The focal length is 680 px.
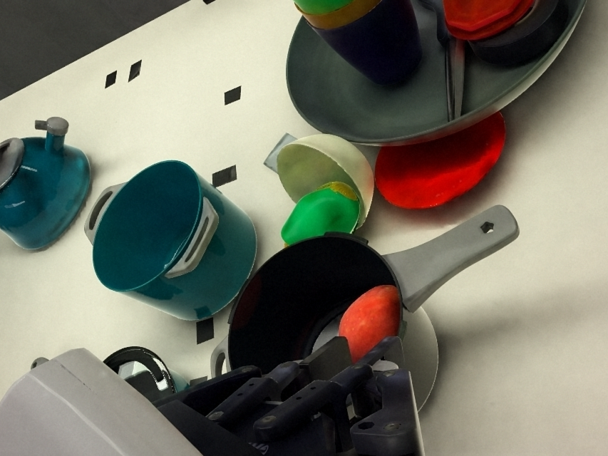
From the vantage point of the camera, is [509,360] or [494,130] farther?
[494,130]

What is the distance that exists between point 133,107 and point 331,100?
29.7 cm

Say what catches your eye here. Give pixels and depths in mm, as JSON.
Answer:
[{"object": "red octagonal disc", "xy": [487, 30], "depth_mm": 486}, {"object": "teal kettle", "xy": [52, 187], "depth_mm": 717}, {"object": "teal pot", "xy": [210, 241], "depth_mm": 513}]

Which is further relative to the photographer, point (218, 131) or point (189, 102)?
point (189, 102)

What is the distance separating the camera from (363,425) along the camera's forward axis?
24.0 cm

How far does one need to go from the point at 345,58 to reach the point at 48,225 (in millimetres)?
386

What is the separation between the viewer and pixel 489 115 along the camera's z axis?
47.0 centimetres

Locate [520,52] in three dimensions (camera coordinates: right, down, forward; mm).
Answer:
(152, -123, 480)

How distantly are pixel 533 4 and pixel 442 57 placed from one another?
7.5 centimetres

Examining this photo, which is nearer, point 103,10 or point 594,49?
point 594,49

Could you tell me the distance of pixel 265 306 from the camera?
1.471ft

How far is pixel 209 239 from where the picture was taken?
0.489 m

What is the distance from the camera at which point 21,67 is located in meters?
1.568

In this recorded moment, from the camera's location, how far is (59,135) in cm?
71.3

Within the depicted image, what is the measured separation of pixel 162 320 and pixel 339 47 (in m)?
0.276

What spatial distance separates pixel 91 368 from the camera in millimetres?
150

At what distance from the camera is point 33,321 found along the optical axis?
2.297ft

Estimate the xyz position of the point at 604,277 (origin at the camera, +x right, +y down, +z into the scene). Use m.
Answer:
(0.177, 0.029, 0.403)
